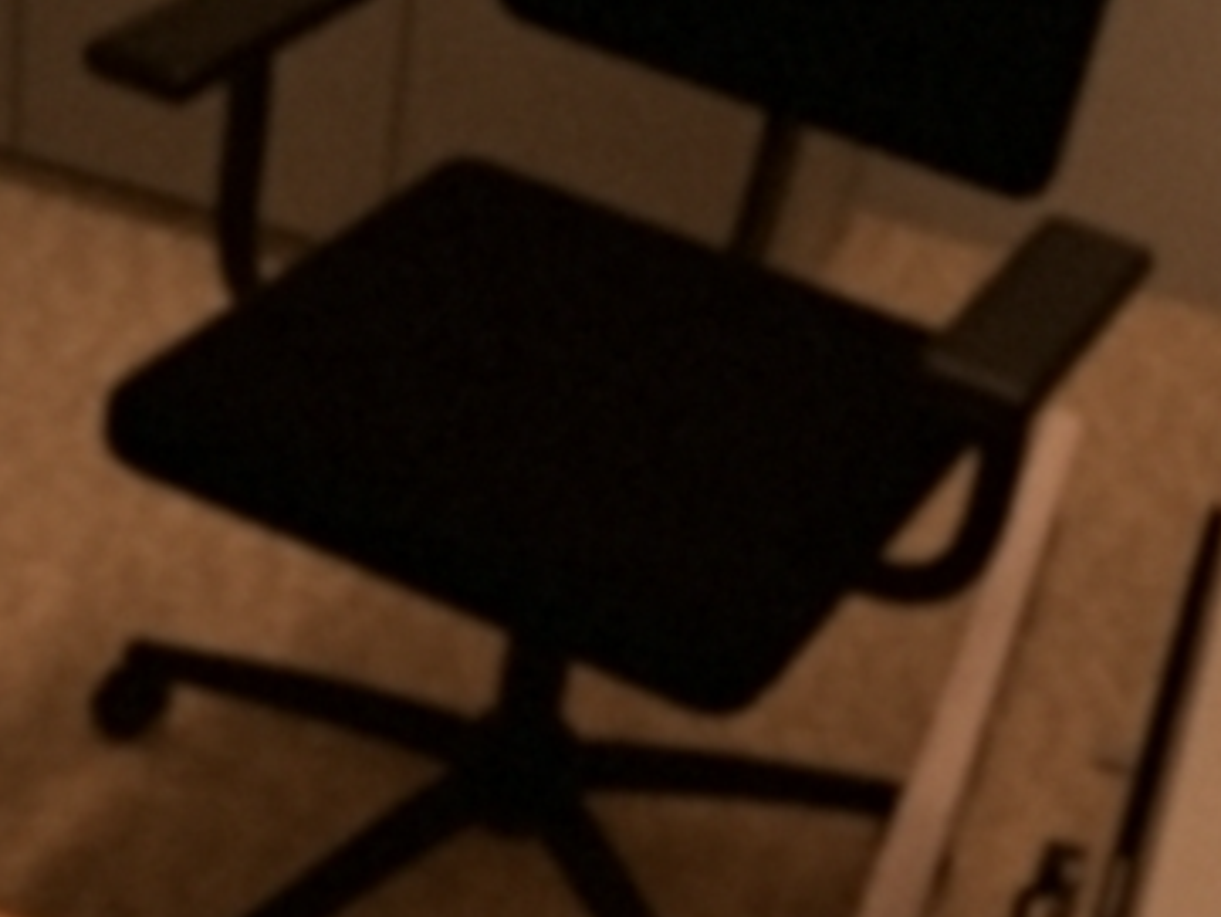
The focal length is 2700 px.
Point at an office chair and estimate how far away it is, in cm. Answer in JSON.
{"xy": [776, 417], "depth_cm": 176.8}
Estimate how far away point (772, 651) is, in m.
1.59
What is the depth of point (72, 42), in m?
2.67
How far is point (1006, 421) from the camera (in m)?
1.54
